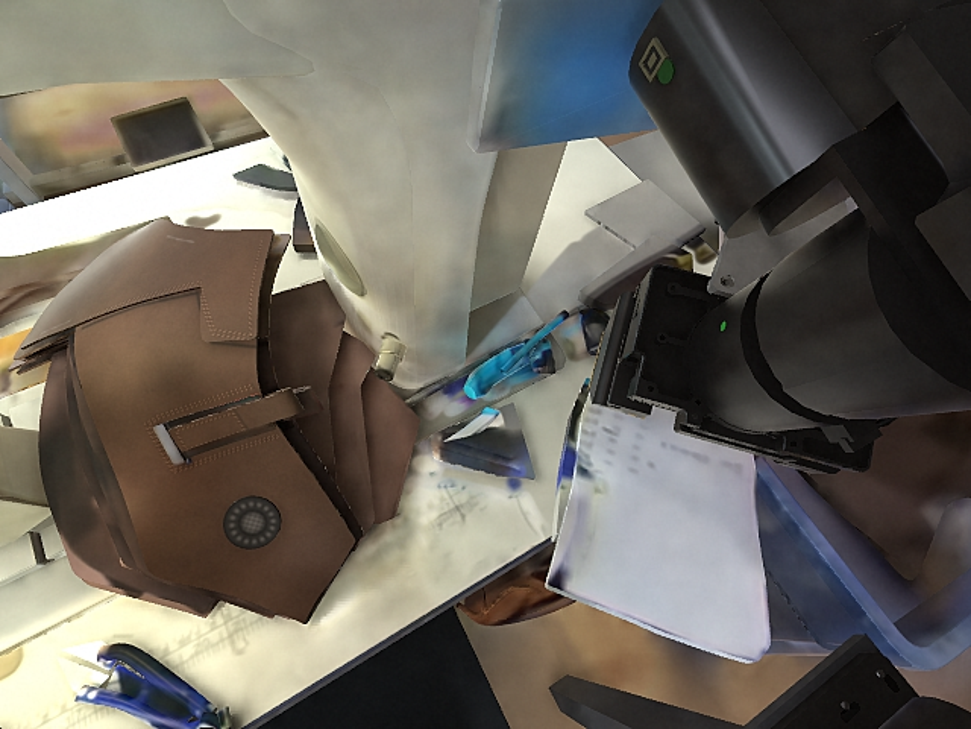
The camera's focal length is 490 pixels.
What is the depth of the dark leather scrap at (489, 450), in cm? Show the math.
True span ~ 6.3 cm
Opposite edges: (448, 463), (524, 440)
Apparent span = sqrt((524 - 448)**2 + (463 - 440)**2) = 79 px
Distance = focal length * true span / apparent span = 490 * 6.3 / 79 = 39.1 cm
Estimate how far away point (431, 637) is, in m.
0.959
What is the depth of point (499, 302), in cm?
45.0
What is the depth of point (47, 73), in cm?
11.5
